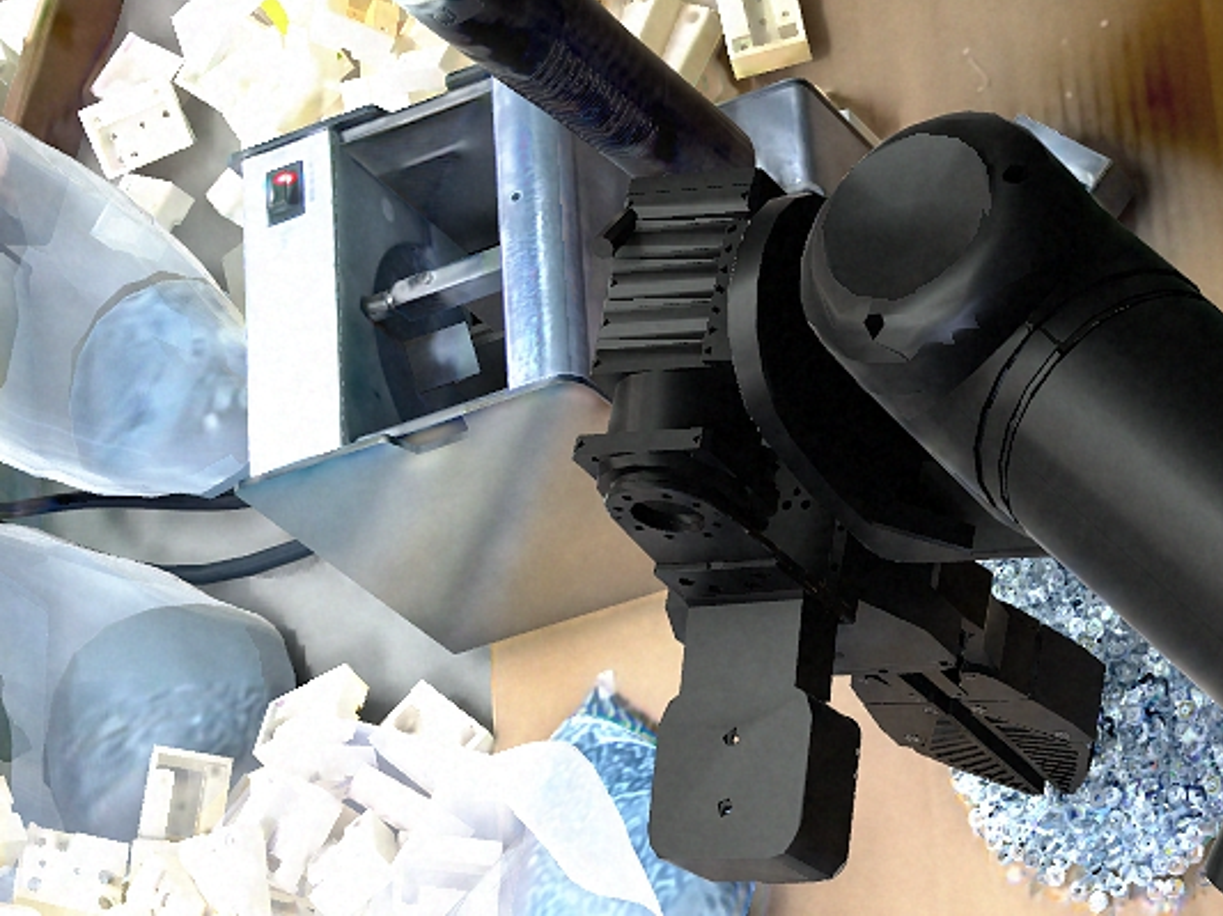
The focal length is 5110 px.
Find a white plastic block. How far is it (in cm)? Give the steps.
Pixel: (783, 19)
Opposite edges: (725, 39), (802, 21)
Size in pixels = √((802 - 725)² + (39 - 21)²) = 79 px
Physical size ≈ 2.8 cm
Depth = focal length · physical size / size in pixels = 5110 · 2.8 / 79 = 181.1 cm
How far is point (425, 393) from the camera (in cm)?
167.8
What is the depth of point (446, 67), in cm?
175.2
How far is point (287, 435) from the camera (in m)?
1.626
